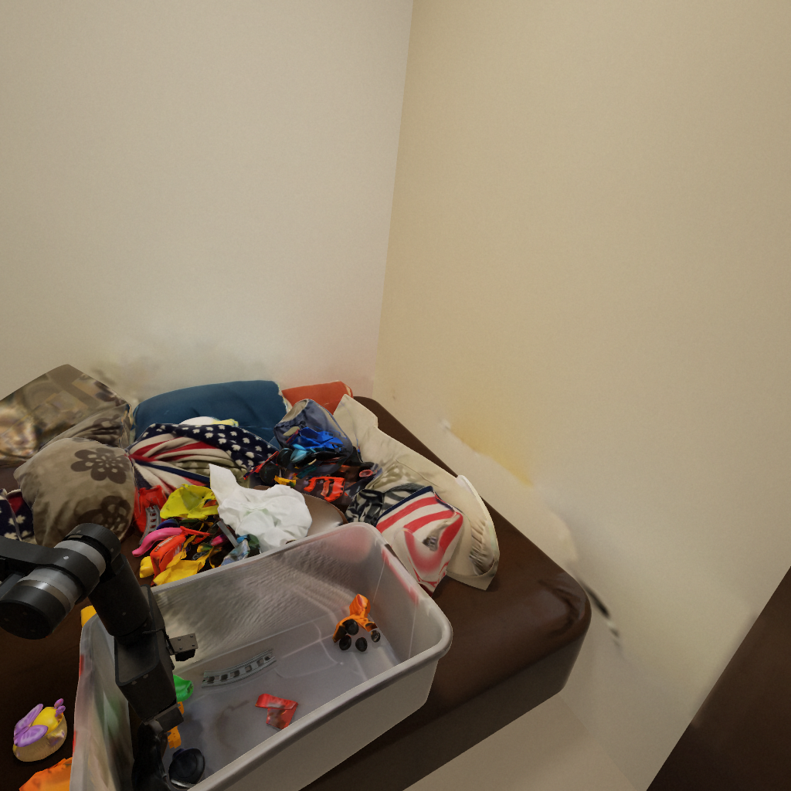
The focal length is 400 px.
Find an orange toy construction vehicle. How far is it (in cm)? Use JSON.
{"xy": [360, 604], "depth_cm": 78.1}
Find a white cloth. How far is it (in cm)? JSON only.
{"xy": [266, 519], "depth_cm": 84.4}
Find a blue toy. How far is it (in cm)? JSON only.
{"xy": [326, 444], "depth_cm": 108.9}
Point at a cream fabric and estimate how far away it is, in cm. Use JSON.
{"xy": [388, 454], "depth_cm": 106.5}
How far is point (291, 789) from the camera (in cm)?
52.6
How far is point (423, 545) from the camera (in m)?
0.825
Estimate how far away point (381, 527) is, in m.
0.886
